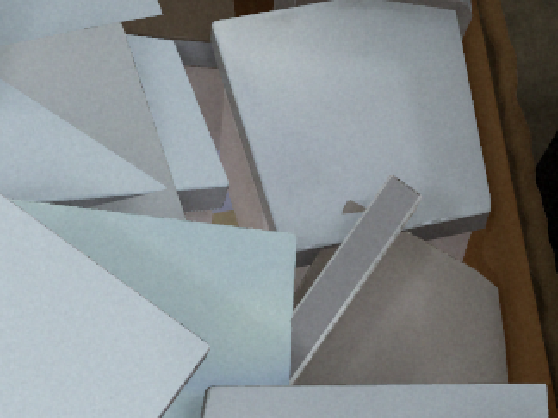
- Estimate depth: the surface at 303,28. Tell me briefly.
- 794 mm.
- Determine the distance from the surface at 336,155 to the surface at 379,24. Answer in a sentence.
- That's roughly 73 mm.
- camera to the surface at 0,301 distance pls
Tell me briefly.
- Roughly 630 mm from the viewpoint.
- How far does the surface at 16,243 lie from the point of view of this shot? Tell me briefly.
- Roughly 636 mm from the viewpoint.
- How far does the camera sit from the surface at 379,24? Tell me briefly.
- About 797 mm.
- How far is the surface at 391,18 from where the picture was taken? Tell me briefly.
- Roughly 800 mm.
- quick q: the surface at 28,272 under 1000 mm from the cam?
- yes
